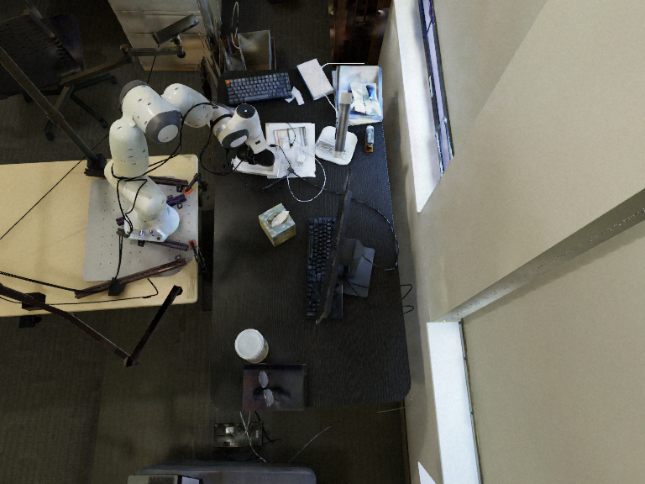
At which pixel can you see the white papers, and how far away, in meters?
[293, 154], 2.147 meters

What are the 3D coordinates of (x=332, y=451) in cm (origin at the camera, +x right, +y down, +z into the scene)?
(5.1, 109.6, 240.8)

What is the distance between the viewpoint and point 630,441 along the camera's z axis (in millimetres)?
817

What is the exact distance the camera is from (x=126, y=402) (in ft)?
8.05

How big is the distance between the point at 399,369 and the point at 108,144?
2304mm

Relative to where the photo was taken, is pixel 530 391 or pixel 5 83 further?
pixel 5 83

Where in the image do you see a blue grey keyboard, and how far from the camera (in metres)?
[249, 92], 2.207 metres

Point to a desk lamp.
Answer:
(342, 136)

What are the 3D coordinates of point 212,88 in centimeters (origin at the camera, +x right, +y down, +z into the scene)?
(-70.2, -98.2, 294.7)

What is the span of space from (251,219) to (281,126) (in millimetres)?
488

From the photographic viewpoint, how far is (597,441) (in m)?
0.91

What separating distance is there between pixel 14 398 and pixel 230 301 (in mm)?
1478

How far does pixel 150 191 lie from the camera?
1.57 metres

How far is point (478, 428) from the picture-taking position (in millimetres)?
1536

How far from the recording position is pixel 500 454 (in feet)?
4.48

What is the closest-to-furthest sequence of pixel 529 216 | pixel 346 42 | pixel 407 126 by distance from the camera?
pixel 529 216
pixel 407 126
pixel 346 42

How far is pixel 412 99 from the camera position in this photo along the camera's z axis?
221.1 cm

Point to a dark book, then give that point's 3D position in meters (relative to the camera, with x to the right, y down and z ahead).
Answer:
(281, 388), at (-0.156, 0.560, 1.760)

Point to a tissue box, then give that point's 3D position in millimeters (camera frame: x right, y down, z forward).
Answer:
[282,230], at (-164, -46, 1888)

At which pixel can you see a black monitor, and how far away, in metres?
(353, 260), 1.727 metres

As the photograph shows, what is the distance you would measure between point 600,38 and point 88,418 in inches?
105.83

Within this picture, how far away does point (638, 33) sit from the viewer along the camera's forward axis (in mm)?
699

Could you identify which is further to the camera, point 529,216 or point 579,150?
point 529,216
